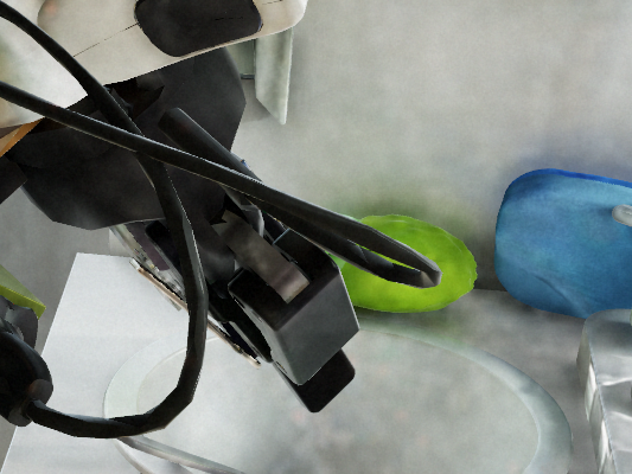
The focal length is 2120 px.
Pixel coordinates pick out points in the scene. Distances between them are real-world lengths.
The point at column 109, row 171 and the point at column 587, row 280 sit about 11.4in from each other.
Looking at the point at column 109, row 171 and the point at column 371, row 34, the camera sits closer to the point at column 109, row 171.
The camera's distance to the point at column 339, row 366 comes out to 28.0in.
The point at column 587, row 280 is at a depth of 32.9in.
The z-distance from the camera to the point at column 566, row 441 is 29.4in.
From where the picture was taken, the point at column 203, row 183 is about 24.3in away.
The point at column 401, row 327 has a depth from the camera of 32.4in.
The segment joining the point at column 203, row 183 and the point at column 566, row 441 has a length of 7.8in.
